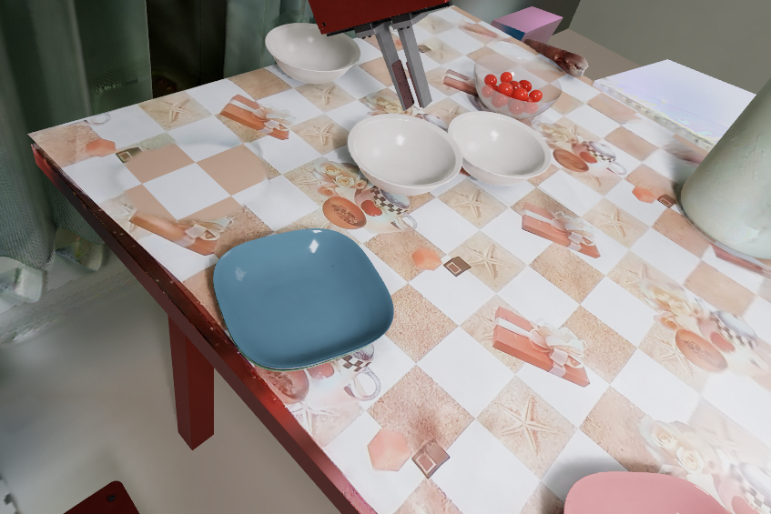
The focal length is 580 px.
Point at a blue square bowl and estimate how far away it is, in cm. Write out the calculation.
Position in the image: (335, 288)
Endpoints: (225, 321), (377, 271)
Size in the image = √((377 − 225)² + (321 − 271)²) = 160 px
Real size ≈ 14.6 cm
Depth = focal length × real size ÷ size in the image = 580 × 14.6 ÷ 160 = 52.9 cm
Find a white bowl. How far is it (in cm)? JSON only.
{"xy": [505, 156], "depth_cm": 77.3}
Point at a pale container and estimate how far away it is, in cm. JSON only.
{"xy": [760, 167], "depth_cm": 66.5}
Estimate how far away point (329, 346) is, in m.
0.501
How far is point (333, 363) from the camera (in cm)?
50.3
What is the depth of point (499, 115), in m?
0.776
